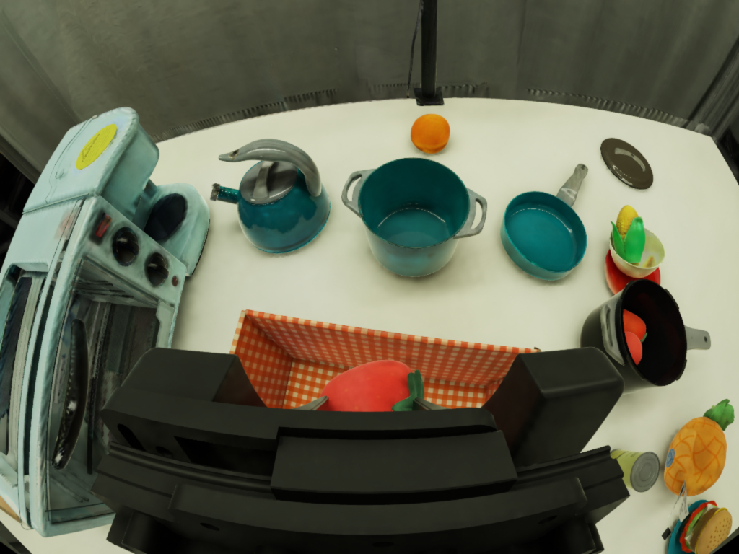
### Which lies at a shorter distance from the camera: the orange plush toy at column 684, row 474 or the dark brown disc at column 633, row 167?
orange plush toy

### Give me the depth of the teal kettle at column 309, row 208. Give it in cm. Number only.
37.6

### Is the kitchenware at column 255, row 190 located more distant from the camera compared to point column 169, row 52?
no

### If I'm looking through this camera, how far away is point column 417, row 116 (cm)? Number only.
48.1

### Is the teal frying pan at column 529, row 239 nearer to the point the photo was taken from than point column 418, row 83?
yes

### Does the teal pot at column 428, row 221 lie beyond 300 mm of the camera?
yes

